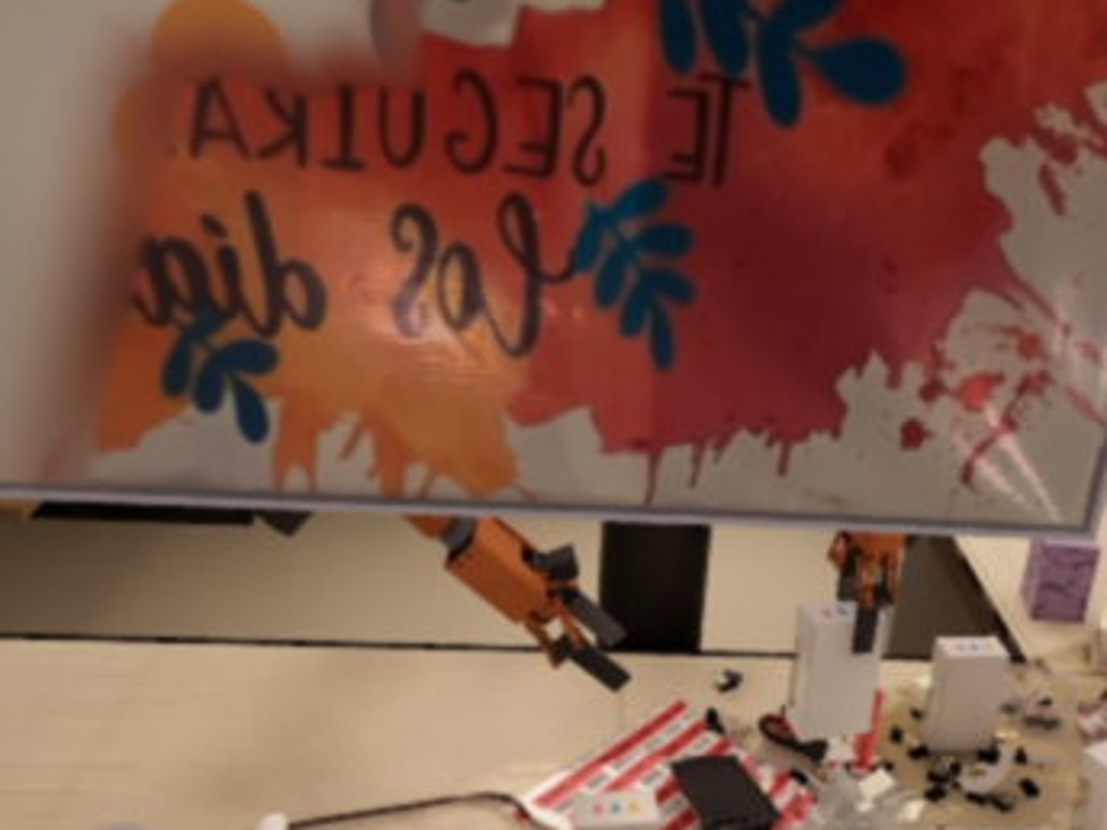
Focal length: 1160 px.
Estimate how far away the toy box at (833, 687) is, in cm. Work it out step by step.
Actual span ≈ 14.8 cm
Opposite edges: (828, 739), (842, 602)
Apparent span = √((842 - 828)² + (739 - 602)²) = 138 px
Distance from the camera = focal length × actual span / apparent span = 1160 × 14.8 / 138 = 124.4 cm
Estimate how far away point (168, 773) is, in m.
1.29
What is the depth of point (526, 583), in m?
0.99
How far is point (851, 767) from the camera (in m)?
1.39
